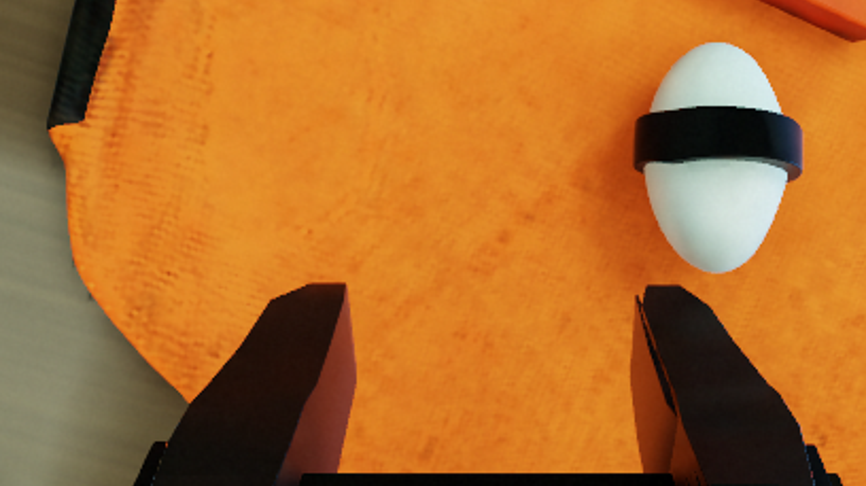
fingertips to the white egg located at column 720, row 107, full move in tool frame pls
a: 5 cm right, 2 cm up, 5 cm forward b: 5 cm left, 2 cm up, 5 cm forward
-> a
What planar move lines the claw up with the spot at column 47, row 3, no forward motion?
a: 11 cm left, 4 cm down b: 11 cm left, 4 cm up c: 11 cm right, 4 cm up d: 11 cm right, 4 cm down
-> b
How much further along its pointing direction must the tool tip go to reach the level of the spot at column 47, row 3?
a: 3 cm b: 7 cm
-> b
